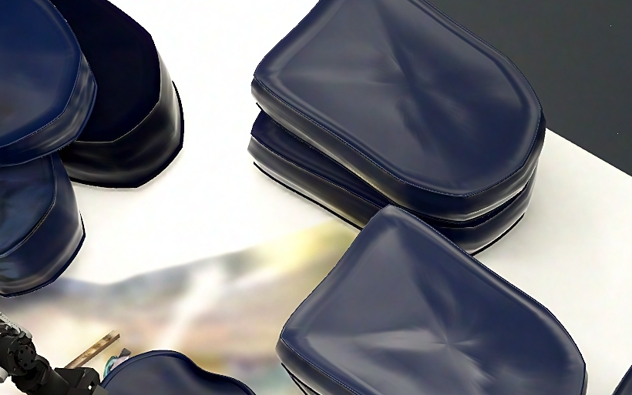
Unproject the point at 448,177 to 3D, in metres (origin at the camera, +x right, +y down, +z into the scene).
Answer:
(0.218, -0.033, 4.440)

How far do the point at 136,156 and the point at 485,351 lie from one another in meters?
0.775

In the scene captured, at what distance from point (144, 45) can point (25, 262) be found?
471 mm

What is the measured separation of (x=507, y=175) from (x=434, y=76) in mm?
216

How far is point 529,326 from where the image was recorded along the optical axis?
4.312 metres

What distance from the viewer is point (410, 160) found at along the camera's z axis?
14.613 ft

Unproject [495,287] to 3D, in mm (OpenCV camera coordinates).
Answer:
(288, 145, 4347)

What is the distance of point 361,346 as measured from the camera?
4303 mm

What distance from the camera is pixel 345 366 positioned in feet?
14.087

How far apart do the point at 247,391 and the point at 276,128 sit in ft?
1.720

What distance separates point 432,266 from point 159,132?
616mm

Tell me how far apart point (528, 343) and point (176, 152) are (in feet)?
2.668

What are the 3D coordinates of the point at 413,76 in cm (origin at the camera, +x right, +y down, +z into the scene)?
(16.3, -20.3, 451.5)

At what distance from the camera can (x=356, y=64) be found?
14.859ft

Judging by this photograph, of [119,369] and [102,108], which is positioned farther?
[102,108]

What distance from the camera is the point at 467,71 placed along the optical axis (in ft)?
14.829

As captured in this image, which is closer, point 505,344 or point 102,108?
point 505,344

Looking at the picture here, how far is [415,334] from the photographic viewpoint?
4.305 meters

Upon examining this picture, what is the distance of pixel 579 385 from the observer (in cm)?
426.8

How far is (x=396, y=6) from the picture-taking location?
4.581 metres

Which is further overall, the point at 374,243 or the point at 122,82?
the point at 122,82
